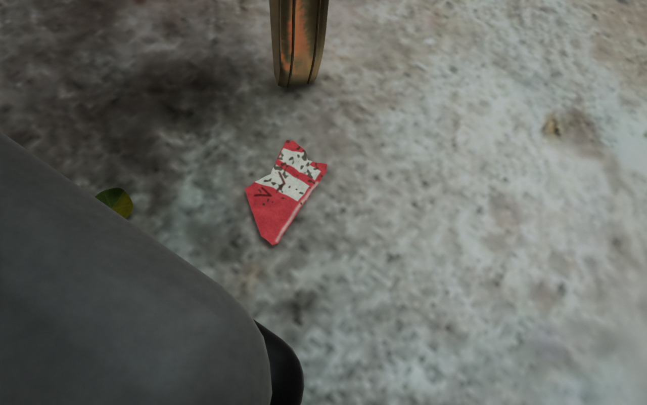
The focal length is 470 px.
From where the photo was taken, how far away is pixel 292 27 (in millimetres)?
331

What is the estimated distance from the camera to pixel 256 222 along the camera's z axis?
34.2 centimetres

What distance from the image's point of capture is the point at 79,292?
0.419ft

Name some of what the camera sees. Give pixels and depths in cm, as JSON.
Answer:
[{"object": "red white scrap", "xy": [272, 206], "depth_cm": 34.9}]

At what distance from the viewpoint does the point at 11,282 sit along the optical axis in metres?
0.126

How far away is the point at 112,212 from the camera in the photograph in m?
0.164

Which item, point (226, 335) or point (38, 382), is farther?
point (226, 335)

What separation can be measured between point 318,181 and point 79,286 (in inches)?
9.69

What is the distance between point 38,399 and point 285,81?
314 mm

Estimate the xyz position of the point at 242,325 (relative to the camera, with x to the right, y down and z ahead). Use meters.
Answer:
(-0.025, 0.038, 0.147)

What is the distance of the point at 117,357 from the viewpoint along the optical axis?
0.121 m

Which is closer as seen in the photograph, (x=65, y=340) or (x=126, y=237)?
(x=65, y=340)

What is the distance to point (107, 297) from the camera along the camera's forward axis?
0.424ft

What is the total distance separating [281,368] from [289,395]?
1.2cm

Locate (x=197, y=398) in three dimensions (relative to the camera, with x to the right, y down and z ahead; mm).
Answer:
(-33, 52, 124)

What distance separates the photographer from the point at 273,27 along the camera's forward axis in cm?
35.8

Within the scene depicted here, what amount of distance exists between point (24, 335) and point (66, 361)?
0.013m
